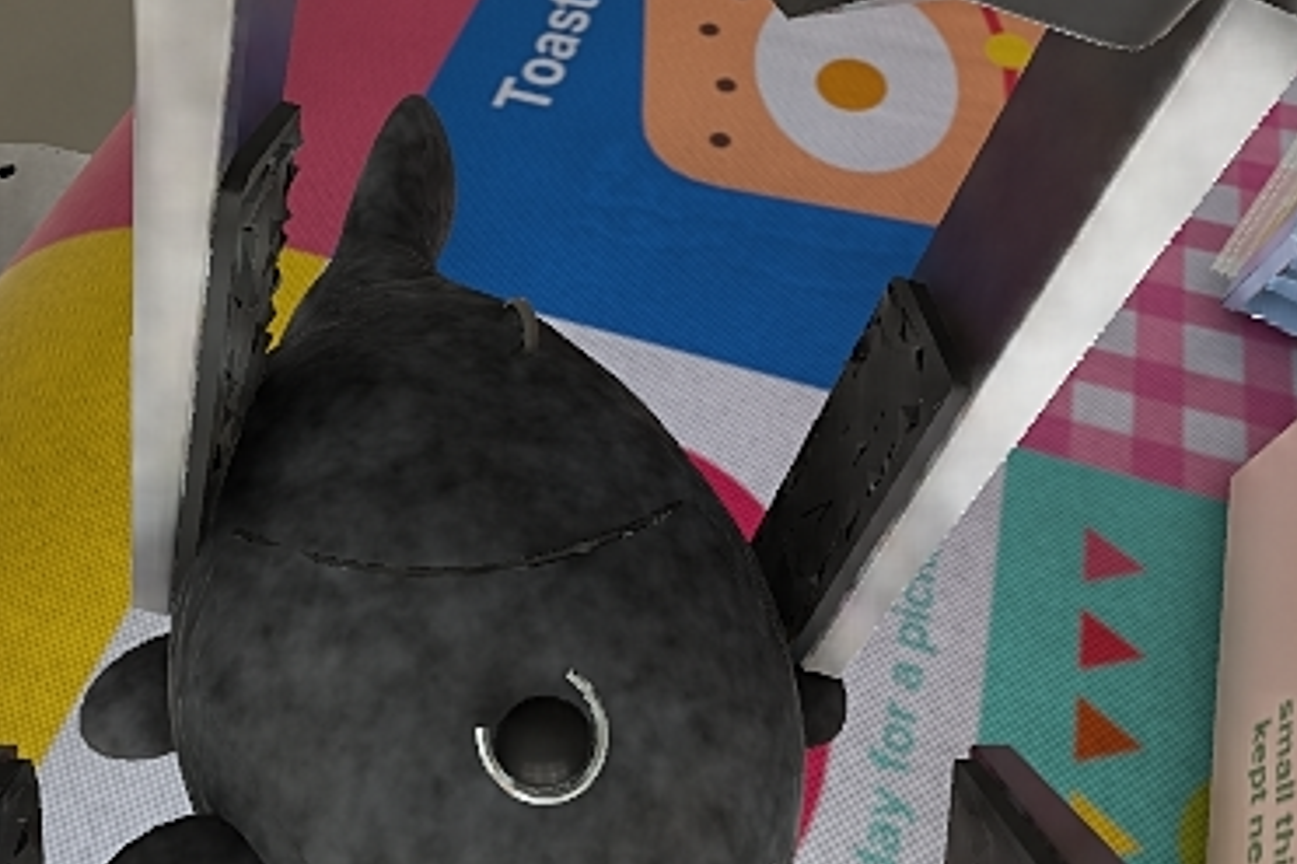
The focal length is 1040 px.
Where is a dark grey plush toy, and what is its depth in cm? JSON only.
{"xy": [477, 802], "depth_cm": 8.9}
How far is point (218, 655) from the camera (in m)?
0.100
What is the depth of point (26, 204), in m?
0.604
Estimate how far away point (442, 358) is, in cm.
11.6
